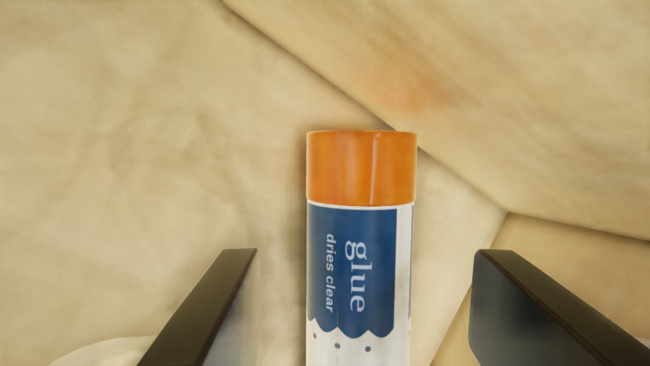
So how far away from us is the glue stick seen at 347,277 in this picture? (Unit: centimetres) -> Maybe 8.1 centimetres.
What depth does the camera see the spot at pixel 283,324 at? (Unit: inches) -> I'd say 4.1 inches.
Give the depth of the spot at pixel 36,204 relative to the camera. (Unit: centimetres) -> Estimated at 8.1 centimetres.
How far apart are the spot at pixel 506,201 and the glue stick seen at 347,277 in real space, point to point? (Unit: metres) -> approx 0.067 metres
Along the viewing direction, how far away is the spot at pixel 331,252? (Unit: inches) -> 3.2 inches.
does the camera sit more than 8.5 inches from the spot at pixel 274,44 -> No
